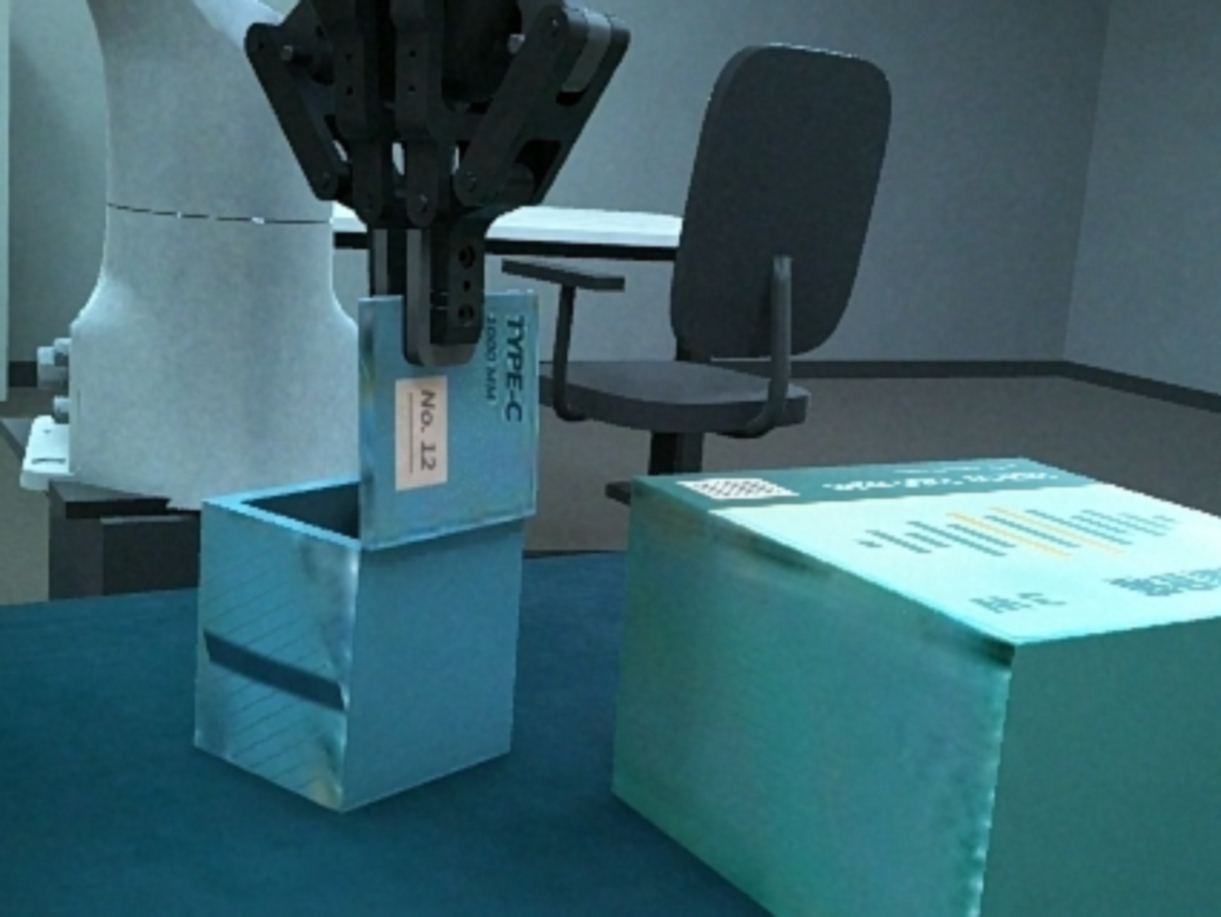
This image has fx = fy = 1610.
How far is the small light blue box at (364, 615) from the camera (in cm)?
47.0
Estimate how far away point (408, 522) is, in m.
0.458
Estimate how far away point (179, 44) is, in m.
0.751
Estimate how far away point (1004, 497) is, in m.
0.499
